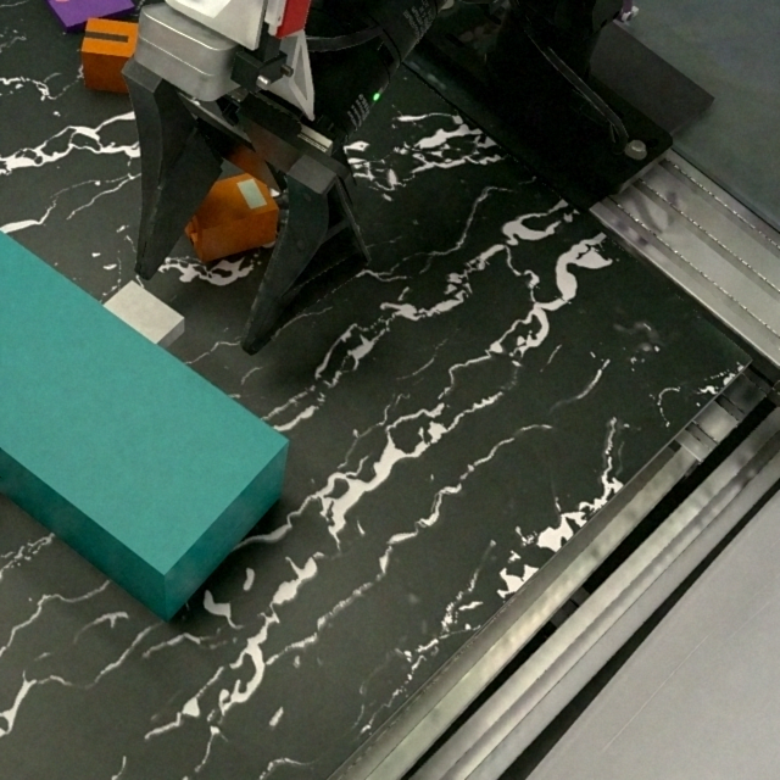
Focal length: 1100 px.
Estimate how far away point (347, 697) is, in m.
0.51
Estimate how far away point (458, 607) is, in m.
0.55
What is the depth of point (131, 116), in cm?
67.8
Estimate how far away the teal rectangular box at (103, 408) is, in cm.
52.1
